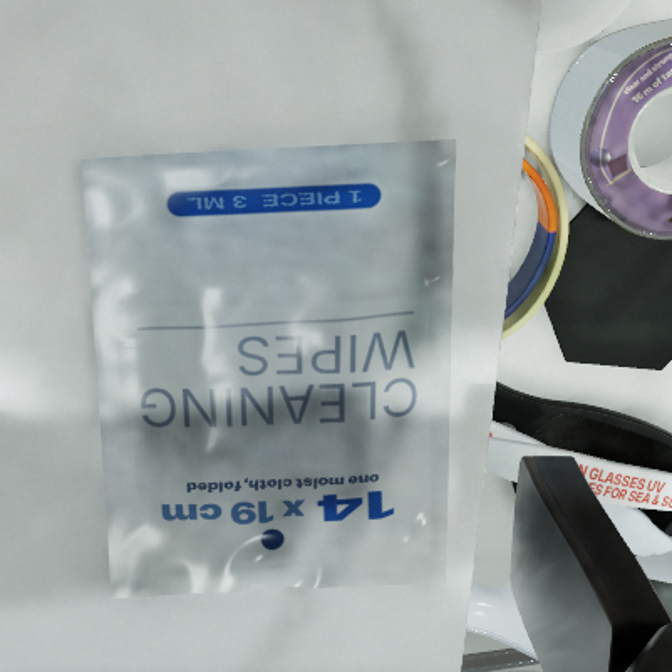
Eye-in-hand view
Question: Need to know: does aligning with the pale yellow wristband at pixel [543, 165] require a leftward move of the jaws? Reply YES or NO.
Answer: NO

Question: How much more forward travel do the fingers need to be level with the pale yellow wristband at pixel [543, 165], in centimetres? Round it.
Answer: 15cm

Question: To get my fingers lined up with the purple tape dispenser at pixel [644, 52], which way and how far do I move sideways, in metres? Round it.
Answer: right 0.11m

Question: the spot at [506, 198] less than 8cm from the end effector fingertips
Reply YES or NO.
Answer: YES

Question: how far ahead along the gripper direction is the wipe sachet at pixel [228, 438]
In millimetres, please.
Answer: 16mm

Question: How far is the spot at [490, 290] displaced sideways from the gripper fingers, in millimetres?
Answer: right 45mm

